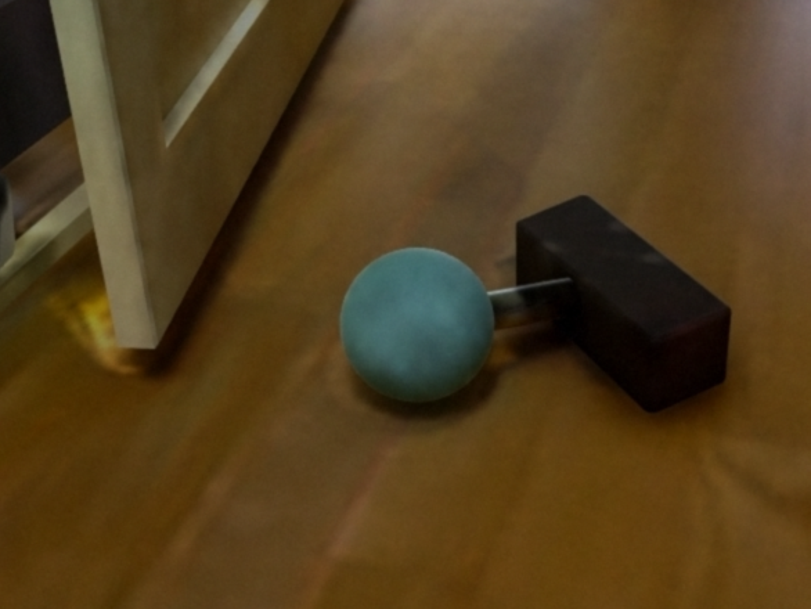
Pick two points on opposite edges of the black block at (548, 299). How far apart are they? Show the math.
Physical size ≈ 14.7 cm
Endpoints: (347, 291), (730, 307)
Apparent size = √((730 - 347)² + (307 - 291)²) = 383 px
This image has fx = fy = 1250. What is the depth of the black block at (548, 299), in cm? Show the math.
Distance = focal length × physical size / apparent size = 1250 × 14.7 / 383 = 48.0 cm
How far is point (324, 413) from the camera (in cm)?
50.5
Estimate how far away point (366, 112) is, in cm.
76.4
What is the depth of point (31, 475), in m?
0.49
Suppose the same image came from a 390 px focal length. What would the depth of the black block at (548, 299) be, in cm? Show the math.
Distance = focal length × physical size / apparent size = 390 × 14.7 / 383 = 15.0 cm
